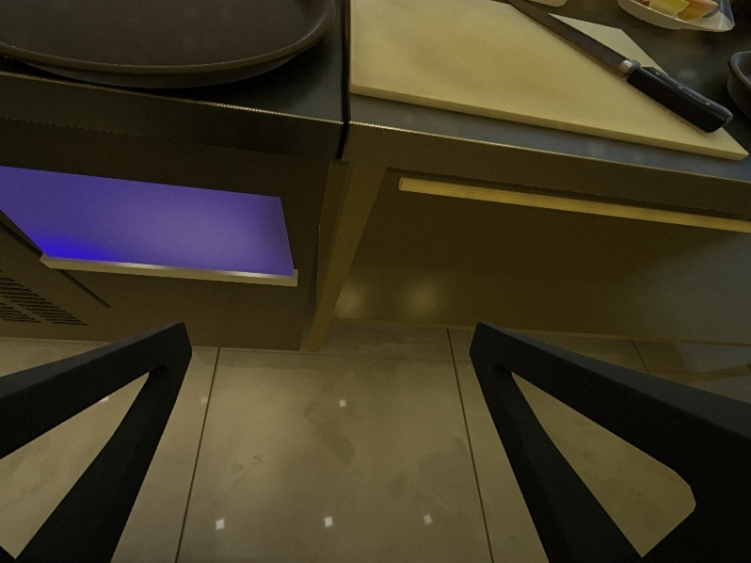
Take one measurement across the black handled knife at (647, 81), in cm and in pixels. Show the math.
Physical size ≈ 30.1 cm
Edge pixels: (514, 8), (724, 124)
Apparent size = √((724 - 514)² + (124 - 8)²) = 240 px
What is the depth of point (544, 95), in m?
0.305
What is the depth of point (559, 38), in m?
0.396
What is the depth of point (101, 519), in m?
0.066
